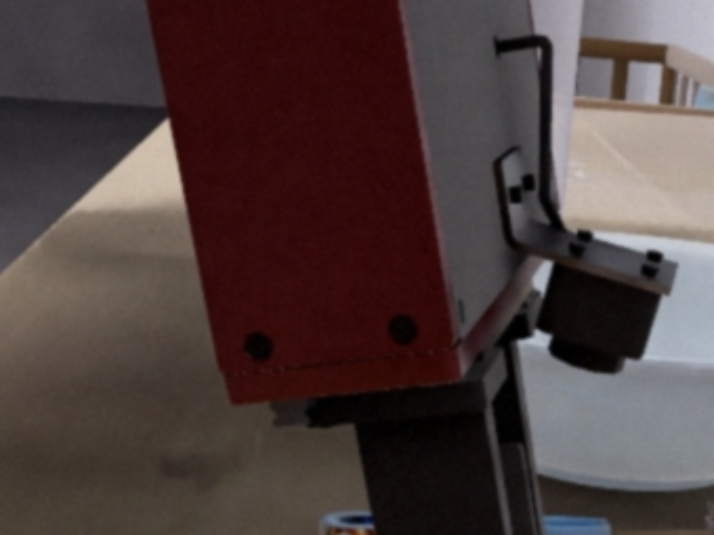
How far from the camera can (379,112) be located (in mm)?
259

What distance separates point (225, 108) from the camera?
0.871 feet

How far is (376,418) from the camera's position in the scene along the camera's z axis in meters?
0.303

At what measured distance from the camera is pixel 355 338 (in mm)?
268

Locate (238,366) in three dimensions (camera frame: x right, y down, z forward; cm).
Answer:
(-2.1, 1.8, 27.4)

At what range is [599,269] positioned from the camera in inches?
12.46

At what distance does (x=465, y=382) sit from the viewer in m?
0.297

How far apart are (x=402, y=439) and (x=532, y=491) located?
5.2 centimetres

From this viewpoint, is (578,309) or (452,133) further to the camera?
(578,309)

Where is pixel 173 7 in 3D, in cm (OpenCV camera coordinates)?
(-3.1, -4.4, 26.4)

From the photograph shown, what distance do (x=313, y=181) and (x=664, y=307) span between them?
0.387m

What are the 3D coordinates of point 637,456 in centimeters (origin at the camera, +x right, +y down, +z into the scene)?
(8.8, 6.0, 47.8)

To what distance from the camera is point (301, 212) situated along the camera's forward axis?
0.266 m

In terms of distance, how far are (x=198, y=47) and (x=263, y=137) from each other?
0.019m

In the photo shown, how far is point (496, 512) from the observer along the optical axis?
0.322 meters

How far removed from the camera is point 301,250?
267 mm

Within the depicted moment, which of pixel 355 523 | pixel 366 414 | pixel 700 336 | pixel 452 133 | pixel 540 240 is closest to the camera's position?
pixel 452 133

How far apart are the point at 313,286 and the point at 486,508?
0.263ft

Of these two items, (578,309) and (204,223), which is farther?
(578,309)

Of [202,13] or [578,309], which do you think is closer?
[202,13]

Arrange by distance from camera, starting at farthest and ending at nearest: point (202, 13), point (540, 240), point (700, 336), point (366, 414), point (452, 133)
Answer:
1. point (700, 336)
2. point (540, 240)
3. point (366, 414)
4. point (452, 133)
5. point (202, 13)
